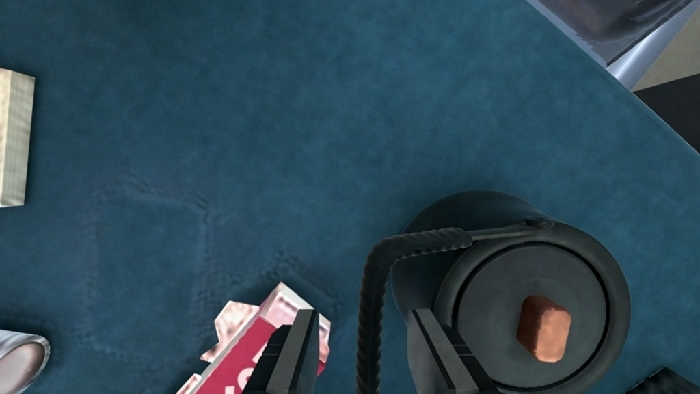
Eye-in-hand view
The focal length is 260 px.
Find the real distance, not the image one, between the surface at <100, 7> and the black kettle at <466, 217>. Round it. 23 cm
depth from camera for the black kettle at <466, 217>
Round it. 12 cm
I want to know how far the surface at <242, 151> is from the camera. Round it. 16 cm
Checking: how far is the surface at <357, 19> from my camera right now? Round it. 15 cm
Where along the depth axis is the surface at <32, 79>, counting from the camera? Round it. 15 cm
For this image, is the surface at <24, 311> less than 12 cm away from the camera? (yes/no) no
